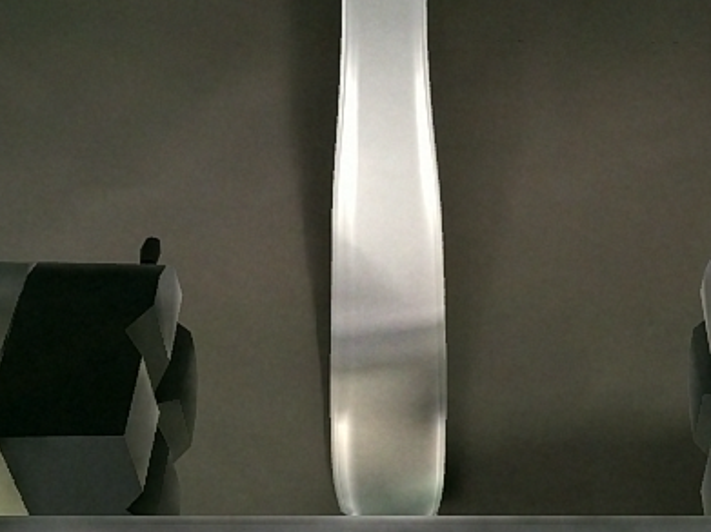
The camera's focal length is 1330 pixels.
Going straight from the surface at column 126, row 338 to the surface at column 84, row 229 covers 3 inches.
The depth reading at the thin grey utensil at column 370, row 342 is 7 inches.
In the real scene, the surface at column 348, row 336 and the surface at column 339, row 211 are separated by 1 inch, point to point.
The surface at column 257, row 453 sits 8 inches from the camera.
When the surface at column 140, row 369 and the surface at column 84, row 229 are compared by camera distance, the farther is the surface at column 84, row 229.
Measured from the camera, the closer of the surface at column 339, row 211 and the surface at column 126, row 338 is the surface at column 126, row 338.
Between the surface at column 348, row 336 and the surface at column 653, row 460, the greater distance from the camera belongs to the surface at column 653, row 460.
